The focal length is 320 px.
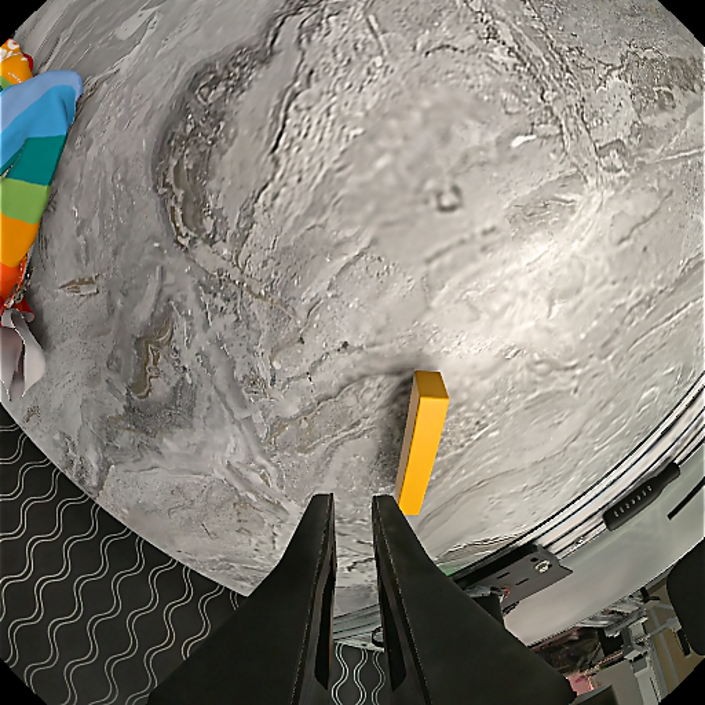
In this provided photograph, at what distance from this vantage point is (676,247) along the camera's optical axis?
12.0 cm

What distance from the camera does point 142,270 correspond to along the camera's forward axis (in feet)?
0.52

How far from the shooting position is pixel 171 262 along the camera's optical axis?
0.508ft

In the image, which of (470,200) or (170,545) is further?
(170,545)

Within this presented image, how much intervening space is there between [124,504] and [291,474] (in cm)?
23.7

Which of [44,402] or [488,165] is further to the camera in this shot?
[44,402]

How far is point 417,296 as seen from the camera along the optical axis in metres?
0.15

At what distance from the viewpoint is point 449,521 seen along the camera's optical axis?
222 millimetres

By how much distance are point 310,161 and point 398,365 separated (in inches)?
4.41

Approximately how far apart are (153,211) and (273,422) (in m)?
0.14

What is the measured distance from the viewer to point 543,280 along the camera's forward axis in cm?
14.3

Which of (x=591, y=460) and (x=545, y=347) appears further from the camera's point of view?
(x=591, y=460)

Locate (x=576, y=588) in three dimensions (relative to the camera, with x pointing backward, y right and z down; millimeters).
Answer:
(-285, 314, 332)

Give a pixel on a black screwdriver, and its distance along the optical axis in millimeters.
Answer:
[650, 496], 178 millimeters

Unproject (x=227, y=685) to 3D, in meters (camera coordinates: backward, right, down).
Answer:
(-0.026, -0.018, 0.048)

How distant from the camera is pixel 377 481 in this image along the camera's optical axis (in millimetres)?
206

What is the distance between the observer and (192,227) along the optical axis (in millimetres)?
146

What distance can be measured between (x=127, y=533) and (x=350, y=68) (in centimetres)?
56.1
